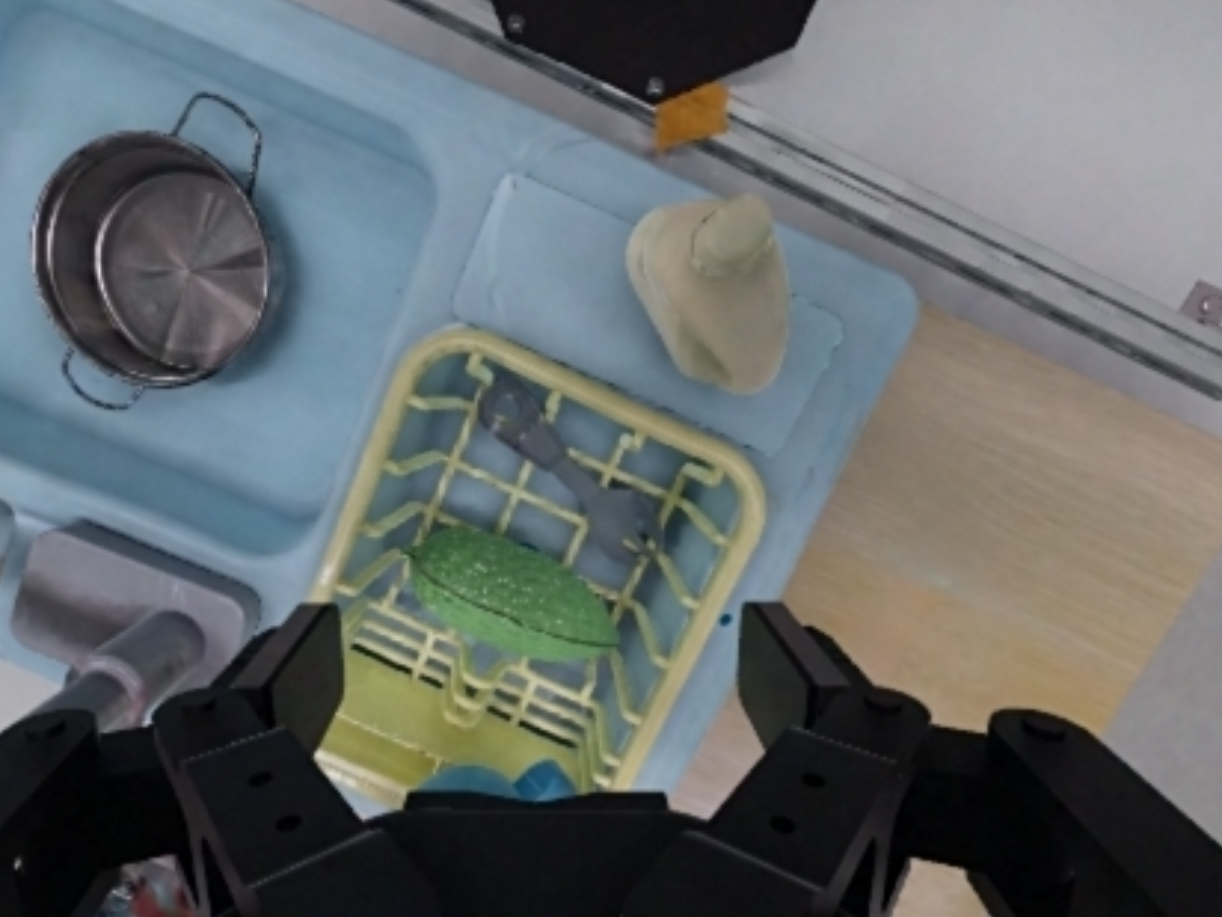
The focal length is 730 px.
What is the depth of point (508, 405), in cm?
32.3
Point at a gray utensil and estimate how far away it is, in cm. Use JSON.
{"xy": [618, 514], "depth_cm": 32.0}
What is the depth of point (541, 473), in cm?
32.8
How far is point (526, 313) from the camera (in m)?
0.25
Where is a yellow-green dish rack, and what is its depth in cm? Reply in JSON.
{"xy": [390, 731], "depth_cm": 28.6}
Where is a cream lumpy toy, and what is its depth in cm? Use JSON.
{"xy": [689, 286], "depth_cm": 17.3}
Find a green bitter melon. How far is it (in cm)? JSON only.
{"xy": [526, 583], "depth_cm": 29.4}
